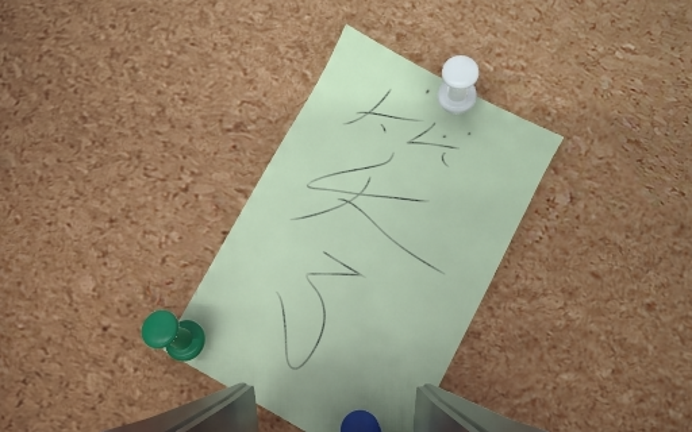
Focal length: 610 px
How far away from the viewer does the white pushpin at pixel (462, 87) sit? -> 4.5 in
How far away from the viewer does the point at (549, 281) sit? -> 4.8 in
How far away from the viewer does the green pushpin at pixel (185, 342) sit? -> 4.5 in
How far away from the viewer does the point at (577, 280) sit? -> 4.8 in
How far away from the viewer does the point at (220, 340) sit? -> 4.7 in
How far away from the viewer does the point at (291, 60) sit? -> 5.2 in
